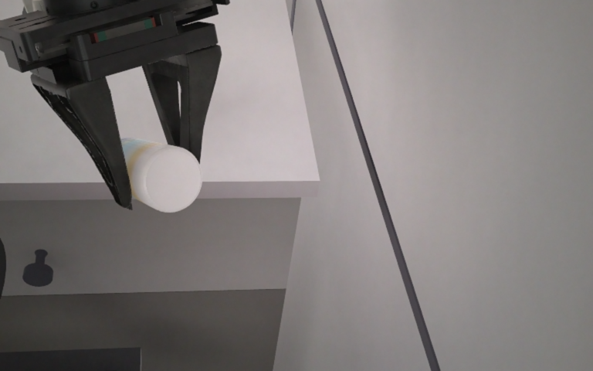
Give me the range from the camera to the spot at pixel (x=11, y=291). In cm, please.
around 65.2 cm
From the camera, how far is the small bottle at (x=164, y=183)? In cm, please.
around 39.0 cm
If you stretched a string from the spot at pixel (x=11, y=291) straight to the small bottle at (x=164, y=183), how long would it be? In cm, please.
around 32.4 cm
